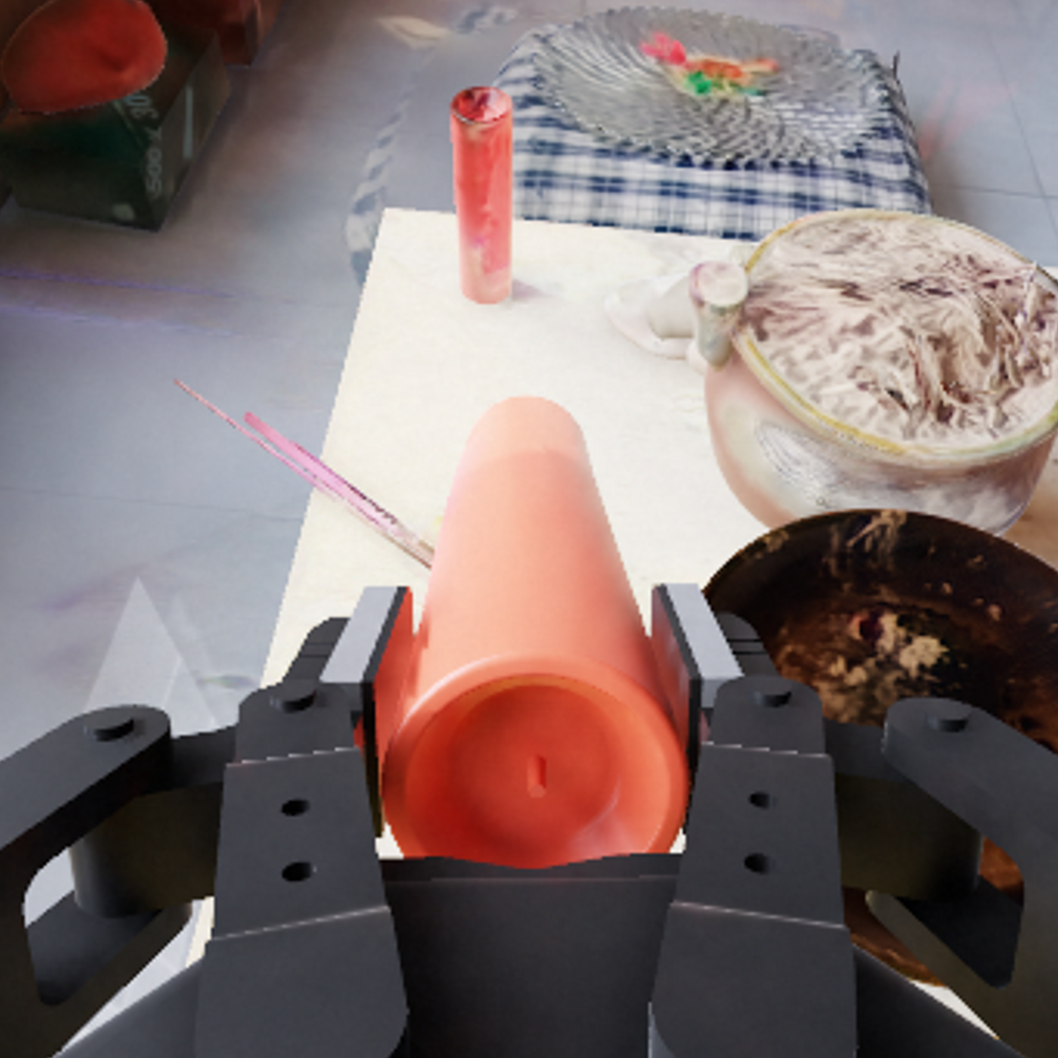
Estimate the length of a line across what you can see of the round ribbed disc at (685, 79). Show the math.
True size ~ 47.4 cm
Endpoints: (537, 55), (880, 112)
Size in the image = sqrt((880 - 537)**2 + (112 - 55)**2) = 348 px
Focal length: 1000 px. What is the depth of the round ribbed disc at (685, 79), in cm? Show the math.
Distance from the camera = focal length * true size / size in the image = 1000 * 47.4 / 348 = 136.2 cm
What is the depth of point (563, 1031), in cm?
6.8
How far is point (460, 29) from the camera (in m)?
1.862
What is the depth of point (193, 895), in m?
0.108
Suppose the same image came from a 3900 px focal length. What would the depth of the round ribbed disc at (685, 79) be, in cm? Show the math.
Distance from the camera = focal length * true size / size in the image = 3900 * 47.4 / 348 = 531.2 cm
